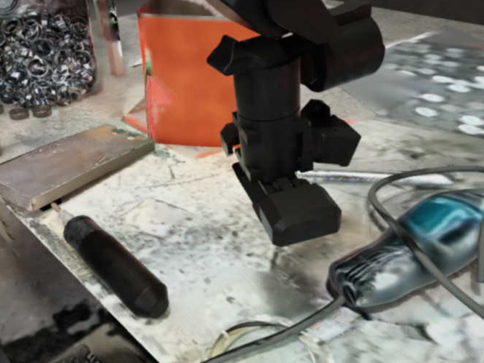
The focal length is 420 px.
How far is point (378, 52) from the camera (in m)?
0.366
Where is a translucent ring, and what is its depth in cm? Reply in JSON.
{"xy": [318, 348], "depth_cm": 42.1}
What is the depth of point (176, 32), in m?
0.670
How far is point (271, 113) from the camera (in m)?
0.356
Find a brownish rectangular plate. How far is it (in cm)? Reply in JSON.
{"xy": [25, 173], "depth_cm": 63.2}
